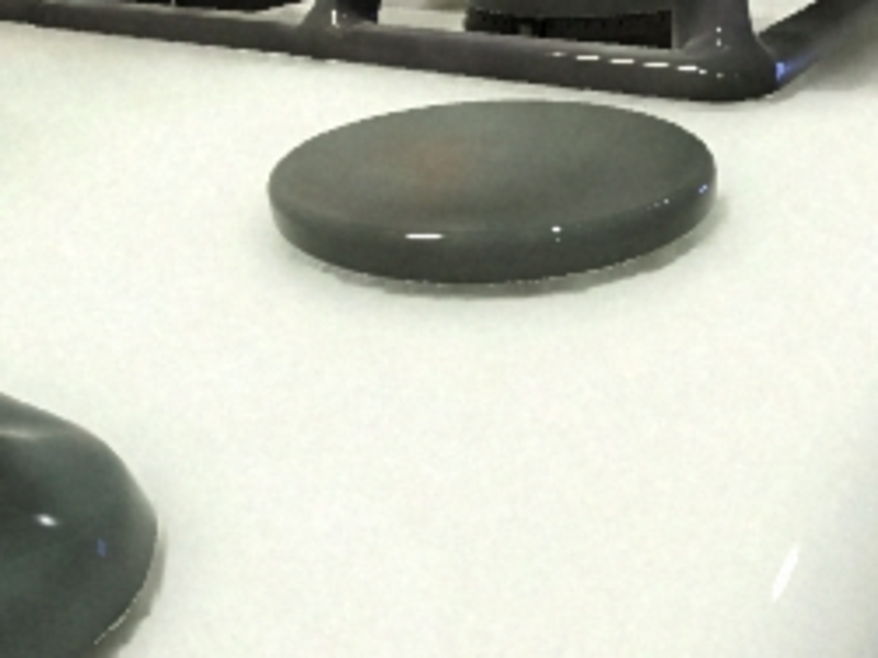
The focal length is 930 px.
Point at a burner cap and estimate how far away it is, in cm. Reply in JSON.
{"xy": [456, 225], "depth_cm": 11.1}
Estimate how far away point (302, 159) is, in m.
0.14
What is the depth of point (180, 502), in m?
0.08
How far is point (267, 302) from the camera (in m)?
0.11
